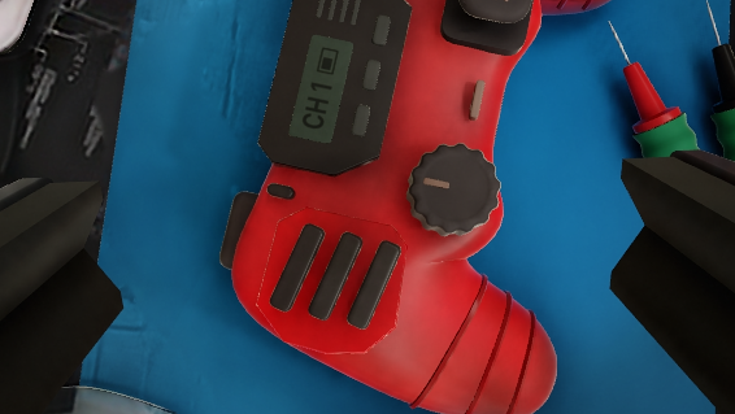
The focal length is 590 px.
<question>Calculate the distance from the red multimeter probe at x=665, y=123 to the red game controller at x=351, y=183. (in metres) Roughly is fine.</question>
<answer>approximately 0.11 m</answer>
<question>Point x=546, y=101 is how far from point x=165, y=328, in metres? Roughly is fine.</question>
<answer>approximately 0.15 m</answer>
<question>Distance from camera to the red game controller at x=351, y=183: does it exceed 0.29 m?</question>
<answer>no</answer>
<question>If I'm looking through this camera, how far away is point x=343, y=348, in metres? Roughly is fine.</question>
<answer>approximately 0.14 m</answer>
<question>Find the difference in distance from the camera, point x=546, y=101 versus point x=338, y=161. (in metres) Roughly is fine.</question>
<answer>approximately 0.06 m</answer>
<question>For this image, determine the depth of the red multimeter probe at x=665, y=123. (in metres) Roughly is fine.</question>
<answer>approximately 0.19 m</answer>
